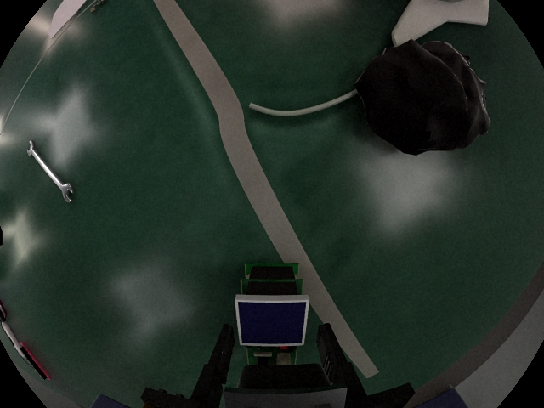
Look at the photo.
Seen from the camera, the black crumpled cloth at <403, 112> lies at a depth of 8.9 centimetres.
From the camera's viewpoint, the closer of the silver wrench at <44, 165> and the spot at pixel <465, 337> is the silver wrench at <44, 165>.
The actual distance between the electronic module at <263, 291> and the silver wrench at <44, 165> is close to 22.9 centimetres.
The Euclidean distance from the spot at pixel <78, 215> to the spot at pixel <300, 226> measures 18.2 centimetres.
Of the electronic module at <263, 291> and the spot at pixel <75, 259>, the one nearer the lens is the electronic module at <263, 291>.
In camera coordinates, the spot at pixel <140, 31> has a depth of 10.1 centimetres.
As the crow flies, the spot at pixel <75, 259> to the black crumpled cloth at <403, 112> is 28.0 centimetres.
